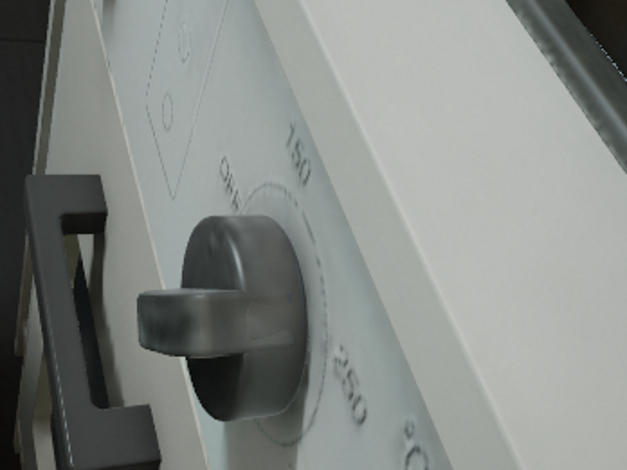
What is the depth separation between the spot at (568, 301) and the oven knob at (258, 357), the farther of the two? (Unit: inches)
2.0 inches.
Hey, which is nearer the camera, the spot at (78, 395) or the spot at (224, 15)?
The spot at (224, 15).
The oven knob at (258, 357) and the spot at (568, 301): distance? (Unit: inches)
2.6 inches.
